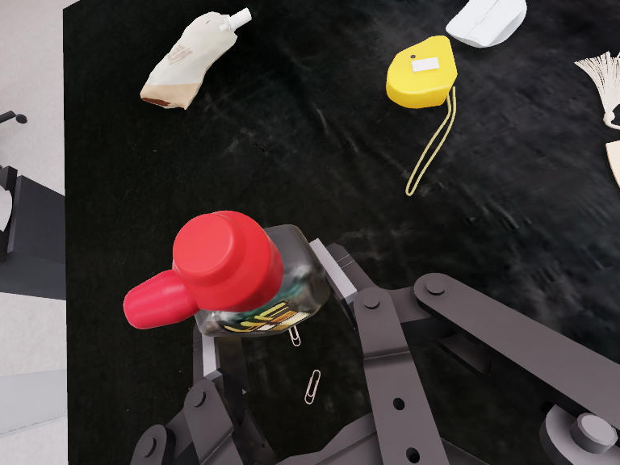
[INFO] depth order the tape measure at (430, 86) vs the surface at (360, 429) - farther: The tape measure at (430, 86).
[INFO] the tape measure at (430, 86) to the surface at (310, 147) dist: 0.140 metres.
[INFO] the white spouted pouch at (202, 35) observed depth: 0.412 metres.
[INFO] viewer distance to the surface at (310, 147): 0.335 metres.
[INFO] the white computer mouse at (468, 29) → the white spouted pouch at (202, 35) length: 0.370 metres.
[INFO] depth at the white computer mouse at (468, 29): 0.336 metres.
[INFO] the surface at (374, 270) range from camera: 0.274 metres.
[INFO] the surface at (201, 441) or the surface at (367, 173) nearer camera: The surface at (201, 441).
